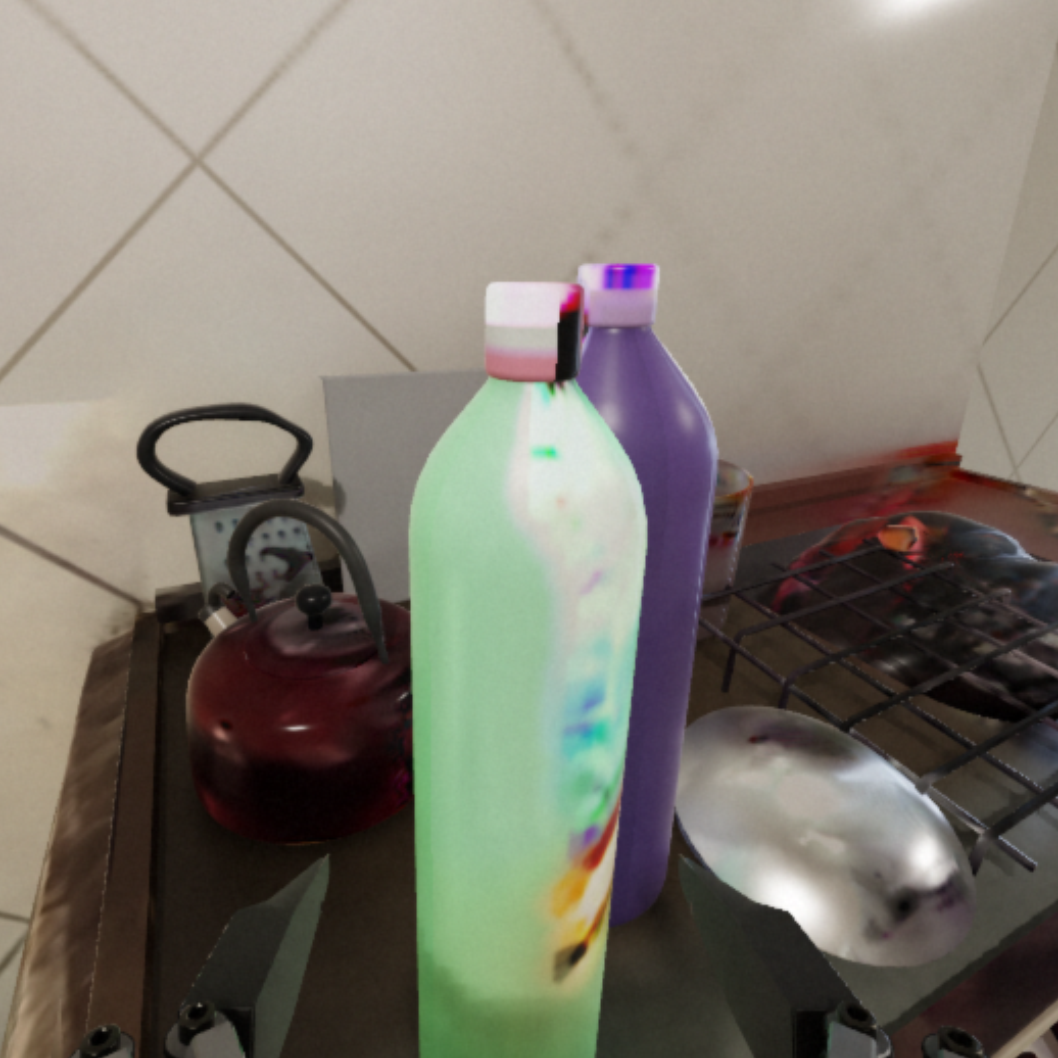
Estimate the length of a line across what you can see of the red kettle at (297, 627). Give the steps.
Real size ≈ 20.4 cm
Opposite edges: (295, 500), (302, 843)
Size in pixels = sqrt((302 - 295)^2 + (843 - 500)^2) = 343 px
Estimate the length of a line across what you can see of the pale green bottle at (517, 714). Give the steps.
Real size ≈ 6.6 cm
Opposite edges: (412, 714), (628, 714)
Size in pixels = 628 - 412 = 216 px
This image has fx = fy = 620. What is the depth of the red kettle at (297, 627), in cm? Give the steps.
Distance from the camera = focal length * real size / size in pixels = 620 * 20.4 / 343 = 36.9 cm
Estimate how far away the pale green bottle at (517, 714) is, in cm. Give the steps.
Distance from the camera = focal length * real size / size in pixels = 620 * 6.6 / 216 = 18.9 cm
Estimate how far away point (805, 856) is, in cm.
32.7
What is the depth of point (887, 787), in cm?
36.6
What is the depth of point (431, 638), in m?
0.176
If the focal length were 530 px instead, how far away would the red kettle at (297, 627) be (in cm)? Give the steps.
Distance from the camera = focal length * real size / size in pixels = 530 * 20.4 / 343 = 31.5 cm
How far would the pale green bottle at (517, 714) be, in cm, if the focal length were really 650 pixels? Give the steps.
Distance from the camera = focal length * real size / size in pixels = 650 * 6.6 / 216 = 19.9 cm
